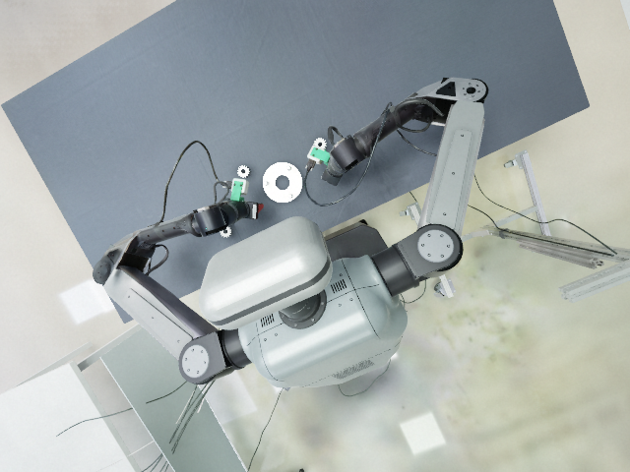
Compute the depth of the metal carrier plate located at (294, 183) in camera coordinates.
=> 37.5in
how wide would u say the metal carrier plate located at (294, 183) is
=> 5.2in
